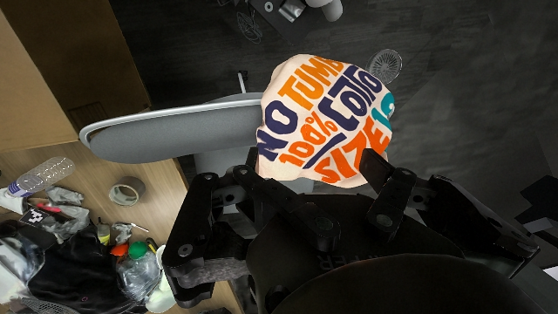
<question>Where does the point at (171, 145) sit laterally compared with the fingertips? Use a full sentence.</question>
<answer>The lateral move that lines the hand up with the point at (171, 145) is 17.3 cm to the left.</answer>
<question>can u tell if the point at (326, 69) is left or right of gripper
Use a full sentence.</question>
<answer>To grasp the point at (326, 69), the jaws have to slide right.</answer>
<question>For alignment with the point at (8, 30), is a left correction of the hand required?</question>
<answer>Yes.</answer>
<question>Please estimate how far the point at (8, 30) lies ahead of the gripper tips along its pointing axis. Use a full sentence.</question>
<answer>Along the tool axis, the point at (8, 30) sits beyond the tool tip by 13.9 cm.</answer>
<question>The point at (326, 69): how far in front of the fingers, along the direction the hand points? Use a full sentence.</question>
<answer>The remaining forward travel before the fingers are even with the point at (326, 69) is 10.3 cm.</answer>
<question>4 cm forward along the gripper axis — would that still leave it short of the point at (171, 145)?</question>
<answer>Yes.</answer>
